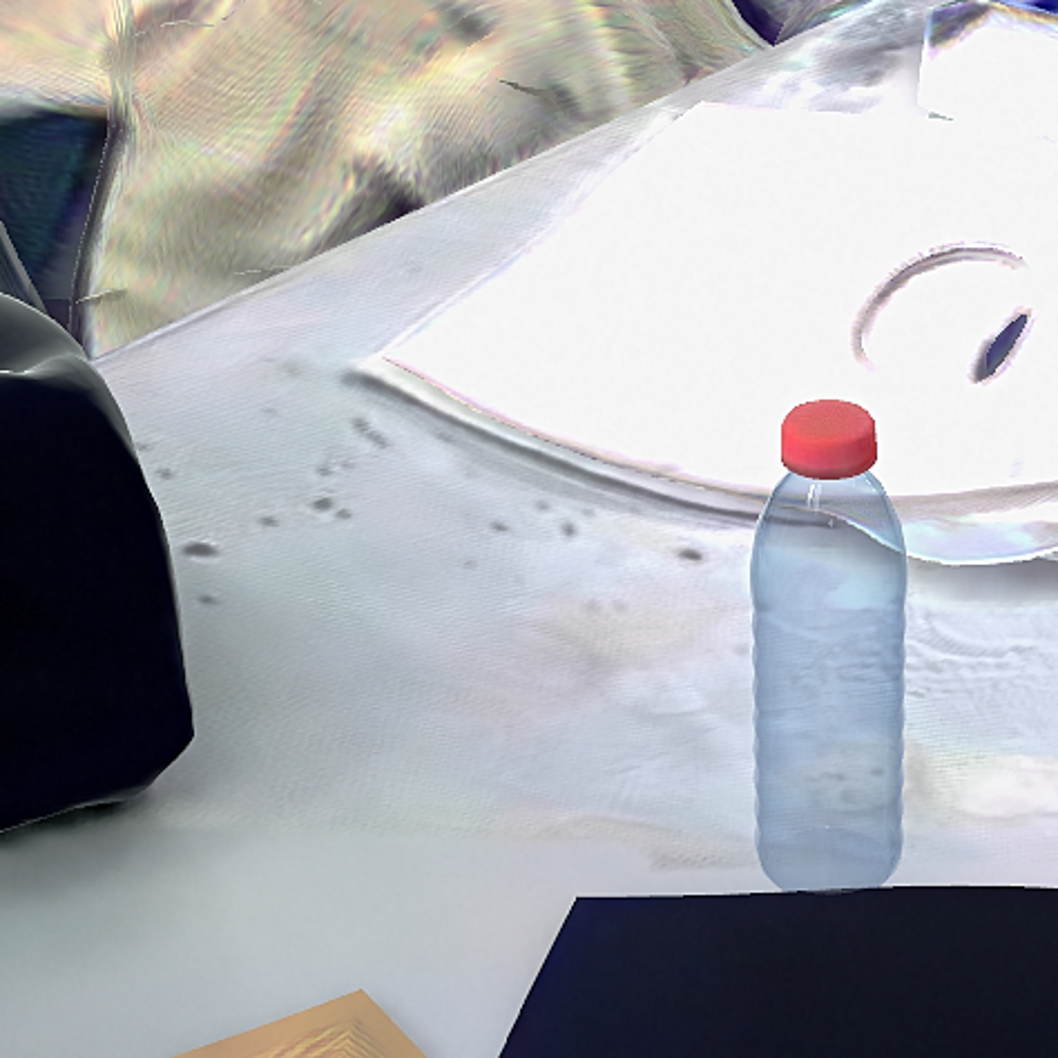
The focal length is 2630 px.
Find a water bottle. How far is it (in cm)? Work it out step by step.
Location: (835, 773)
Edge pixels: (752, 681), (905, 681)
Size in pixels = 905 - 752 = 153 px
Real size ~ 6.5 cm
Distance from the camera = focal length * real size / size in pixels = 2630 * 6.5 / 153 = 111.7 cm
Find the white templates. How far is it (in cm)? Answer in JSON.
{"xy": [679, 320], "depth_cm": 161.0}
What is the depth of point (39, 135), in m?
1.991
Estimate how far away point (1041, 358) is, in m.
1.566
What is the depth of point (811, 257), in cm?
169.3
